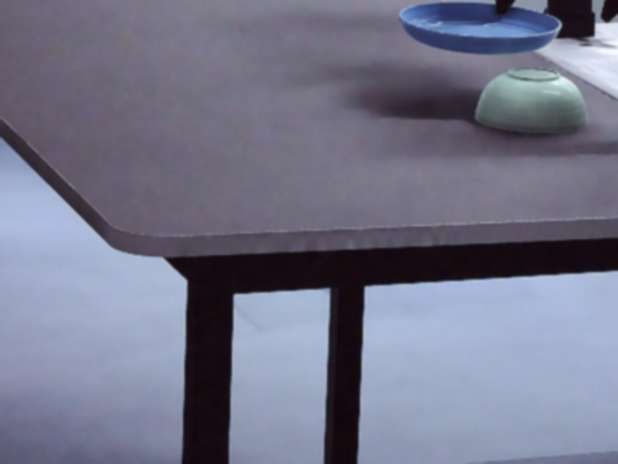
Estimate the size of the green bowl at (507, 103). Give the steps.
Physical size: about 12.2 cm
Edges: (480, 100), (583, 100)
Size in the image = 583 - 480 = 103 px
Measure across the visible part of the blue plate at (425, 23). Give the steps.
Physical size: about 18.6 cm
Edges: (405, 28), (560, 28)
Size in the image = 560 - 405 = 155 px
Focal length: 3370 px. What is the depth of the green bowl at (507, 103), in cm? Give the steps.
Depth = focal length * physical size / size in the image = 3370 * 12.2 / 103 = 399.2 cm
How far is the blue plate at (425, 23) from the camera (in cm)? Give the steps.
Depth = focal length * physical size / size in the image = 3370 * 18.6 / 155 = 404.4 cm
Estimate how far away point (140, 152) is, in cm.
376.0
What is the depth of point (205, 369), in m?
3.47
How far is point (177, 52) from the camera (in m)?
4.28
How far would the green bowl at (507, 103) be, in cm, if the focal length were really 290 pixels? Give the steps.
Depth = focal length * physical size / size in the image = 290 * 12.2 / 103 = 34.3 cm
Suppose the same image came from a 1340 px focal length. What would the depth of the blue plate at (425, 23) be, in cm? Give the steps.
Depth = focal length * physical size / size in the image = 1340 * 18.6 / 155 = 160.8 cm
